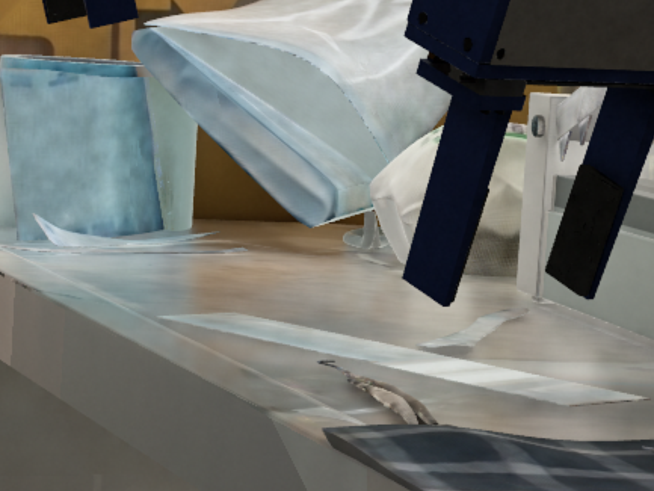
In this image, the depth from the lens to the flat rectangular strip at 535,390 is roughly one hundred ten centimetres.
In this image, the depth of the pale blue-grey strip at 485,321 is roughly one hundred thirty-two centimetres.
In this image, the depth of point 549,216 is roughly one hundred forty centimetres.
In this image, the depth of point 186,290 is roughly one hundred thirty-eight centimetres.
